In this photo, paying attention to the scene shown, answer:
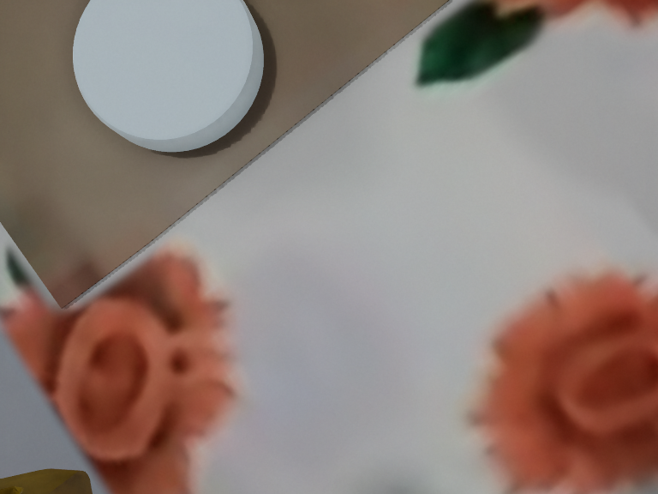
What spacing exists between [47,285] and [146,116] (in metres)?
0.062

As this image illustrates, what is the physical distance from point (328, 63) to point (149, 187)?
0.067m

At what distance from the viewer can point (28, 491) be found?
8.0 centimetres

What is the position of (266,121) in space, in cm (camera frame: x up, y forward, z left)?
(3.9, 20.1, 1.9)

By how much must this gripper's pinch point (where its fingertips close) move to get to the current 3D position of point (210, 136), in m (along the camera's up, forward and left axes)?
(0.071, 0.105, 0.039)

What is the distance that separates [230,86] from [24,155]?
7.2 cm

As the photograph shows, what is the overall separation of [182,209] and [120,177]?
0.074 feet

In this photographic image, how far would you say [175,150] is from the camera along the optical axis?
20.0cm

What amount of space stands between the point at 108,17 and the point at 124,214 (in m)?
0.059

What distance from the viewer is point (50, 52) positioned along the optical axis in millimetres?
207

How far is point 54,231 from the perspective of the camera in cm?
20.3

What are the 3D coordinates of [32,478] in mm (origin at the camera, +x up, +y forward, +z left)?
(-30, 84, 38)

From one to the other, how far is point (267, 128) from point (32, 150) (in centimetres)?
7.5

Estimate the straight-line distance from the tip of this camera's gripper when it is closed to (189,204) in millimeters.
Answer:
130

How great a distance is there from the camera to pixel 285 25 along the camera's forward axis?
202mm

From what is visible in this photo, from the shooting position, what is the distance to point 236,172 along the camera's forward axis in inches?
7.92

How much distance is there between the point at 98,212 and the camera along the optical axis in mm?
203

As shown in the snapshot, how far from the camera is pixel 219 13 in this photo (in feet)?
0.627

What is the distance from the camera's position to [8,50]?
0.208 metres

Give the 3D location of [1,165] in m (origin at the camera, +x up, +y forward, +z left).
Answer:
(0.026, 0.206, 0.104)
